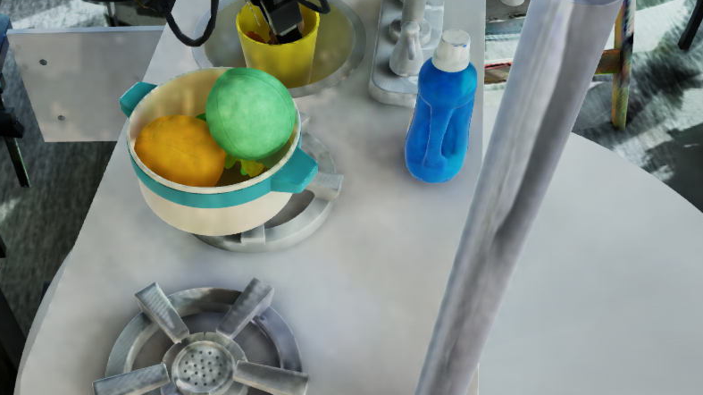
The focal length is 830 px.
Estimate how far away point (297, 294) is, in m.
0.593
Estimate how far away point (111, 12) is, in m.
2.491
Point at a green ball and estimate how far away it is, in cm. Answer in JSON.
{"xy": [260, 105], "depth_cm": 55.9}
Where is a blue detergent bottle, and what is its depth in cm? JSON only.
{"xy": [435, 117], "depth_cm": 59.1}
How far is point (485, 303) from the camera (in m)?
0.352
